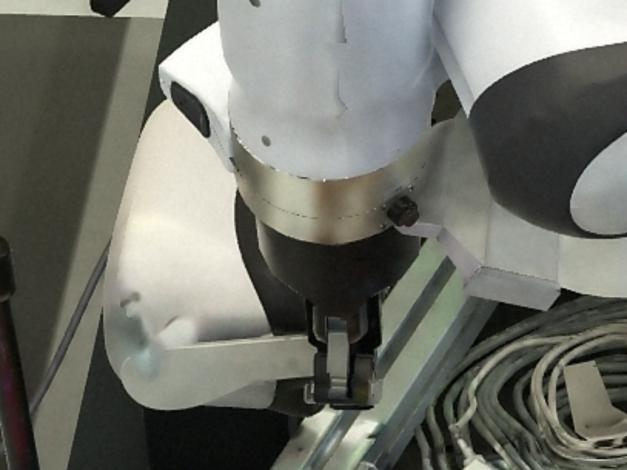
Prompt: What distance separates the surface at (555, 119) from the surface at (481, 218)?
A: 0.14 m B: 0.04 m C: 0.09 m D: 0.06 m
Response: A

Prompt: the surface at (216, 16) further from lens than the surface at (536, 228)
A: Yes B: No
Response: A

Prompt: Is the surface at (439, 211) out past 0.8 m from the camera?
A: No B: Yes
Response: B

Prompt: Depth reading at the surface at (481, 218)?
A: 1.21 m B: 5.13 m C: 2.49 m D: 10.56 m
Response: A

